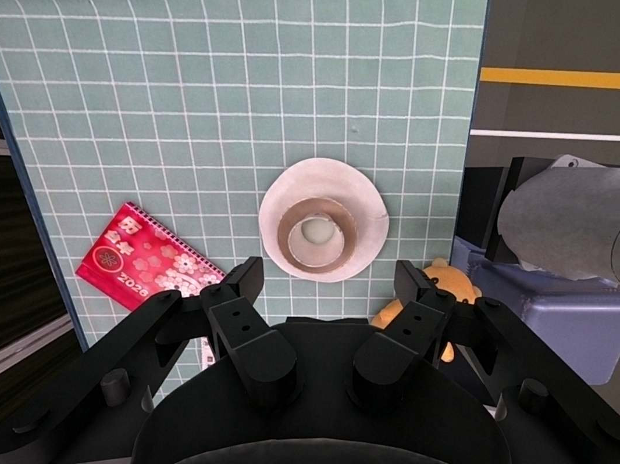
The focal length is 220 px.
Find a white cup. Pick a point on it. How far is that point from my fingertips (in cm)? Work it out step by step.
Where the fingertips would meet: pixel (329, 268), depth ≈ 15.1 cm
White cup: pixel (323, 246), depth ≈ 36.1 cm
Ahead = object depth − fingertip depth = 36.1 − 15.1 = 21.0 cm
Right of the fingertips ≈ -1.2 cm
Down from the fingertips ≈ 0.0 cm
Distance = √(ahead² + right² + down²) = √(21.0² + (-1.2)² + 0.0²) = 21.0 cm
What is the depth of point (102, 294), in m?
0.412
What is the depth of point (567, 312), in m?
0.395
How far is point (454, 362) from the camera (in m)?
0.606
